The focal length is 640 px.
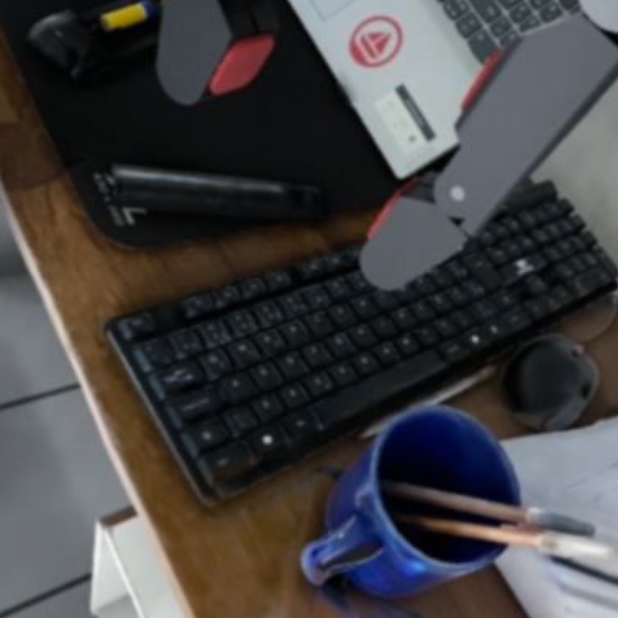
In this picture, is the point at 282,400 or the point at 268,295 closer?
the point at 282,400

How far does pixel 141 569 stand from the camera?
0.559m

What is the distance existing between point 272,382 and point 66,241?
0.515 feet

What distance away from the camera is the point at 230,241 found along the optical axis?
0.466 meters

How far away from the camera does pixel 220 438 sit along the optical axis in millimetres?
362

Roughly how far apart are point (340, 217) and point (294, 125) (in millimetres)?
91

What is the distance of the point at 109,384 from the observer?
15.15 inches

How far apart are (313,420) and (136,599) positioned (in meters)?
0.284

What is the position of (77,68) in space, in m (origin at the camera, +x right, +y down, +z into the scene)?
(-0.154, -0.163, 0.491)

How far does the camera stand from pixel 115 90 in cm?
50.5

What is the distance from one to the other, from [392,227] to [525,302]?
0.269 m

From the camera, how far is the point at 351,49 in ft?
1.932

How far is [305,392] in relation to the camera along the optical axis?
397mm

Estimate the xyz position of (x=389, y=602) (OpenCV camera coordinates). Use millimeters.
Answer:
(47, 173, 356)

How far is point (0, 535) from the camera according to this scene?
1.004m
